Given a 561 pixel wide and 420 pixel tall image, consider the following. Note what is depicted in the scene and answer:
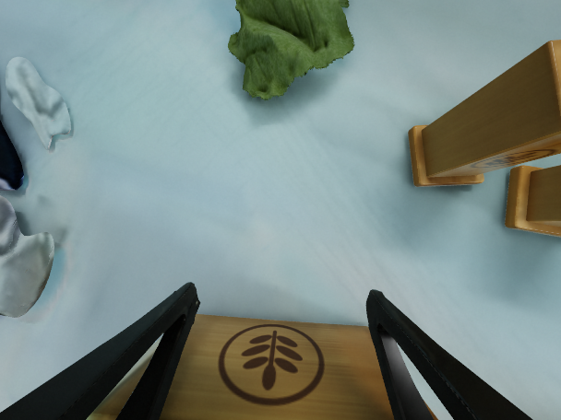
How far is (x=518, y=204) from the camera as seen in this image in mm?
147

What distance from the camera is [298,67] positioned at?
0.14m

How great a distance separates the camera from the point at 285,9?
133 mm

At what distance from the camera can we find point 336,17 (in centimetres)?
13.9

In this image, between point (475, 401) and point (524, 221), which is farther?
point (524, 221)

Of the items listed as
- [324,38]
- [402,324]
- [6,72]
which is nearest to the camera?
[402,324]

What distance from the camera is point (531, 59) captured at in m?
0.09

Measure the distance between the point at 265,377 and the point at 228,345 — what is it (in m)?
0.04

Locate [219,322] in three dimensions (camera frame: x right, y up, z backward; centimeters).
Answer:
(-5.2, -9.5, -14.5)

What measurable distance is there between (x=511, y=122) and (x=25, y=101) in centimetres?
39.7

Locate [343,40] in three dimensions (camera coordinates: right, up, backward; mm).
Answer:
(53, 144, -149)

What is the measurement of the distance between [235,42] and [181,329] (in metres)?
0.21

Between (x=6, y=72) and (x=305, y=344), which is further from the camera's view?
(x=6, y=72)

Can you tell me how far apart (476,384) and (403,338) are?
0.02 meters

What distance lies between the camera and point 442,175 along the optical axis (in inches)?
5.73

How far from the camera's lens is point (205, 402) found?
8.1 cm

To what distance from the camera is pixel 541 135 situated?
0.272 ft
